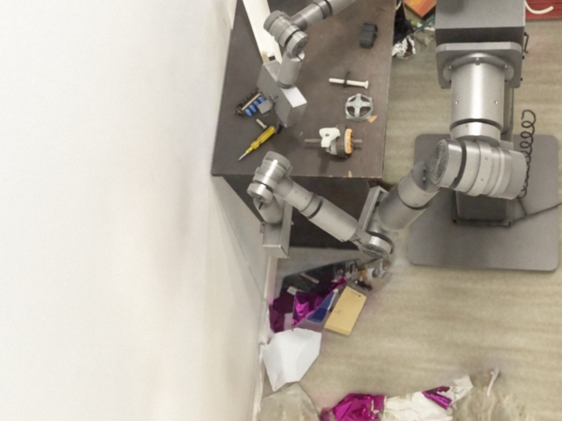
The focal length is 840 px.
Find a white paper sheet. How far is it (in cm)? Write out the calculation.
Position in the image: (296, 351)
Opposite edges: (265, 365), (319, 347)
Size in pixels = √((319 − 265)² + (365 − 347)²) = 57 px
True size ≈ 19.7 cm
Depth = focal length × true size / size in pixels = 840 × 19.7 / 57 = 290.3 cm
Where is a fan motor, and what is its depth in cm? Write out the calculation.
Position in the image: (343, 137)
Opposite edges: (328, 151), (340, 124)
Size in pixels = √((340 − 328)² + (151 − 124)²) = 30 px
True size ≈ 7.7 cm
Depth = focal length × true size / size in pixels = 840 × 7.7 / 30 = 215.6 cm
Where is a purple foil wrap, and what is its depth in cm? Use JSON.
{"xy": [307, 307], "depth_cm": 280.8}
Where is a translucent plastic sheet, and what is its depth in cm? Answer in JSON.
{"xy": [297, 415], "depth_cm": 276.4}
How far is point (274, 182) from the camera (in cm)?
180.5
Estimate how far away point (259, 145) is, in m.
2.285
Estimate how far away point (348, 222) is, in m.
1.878
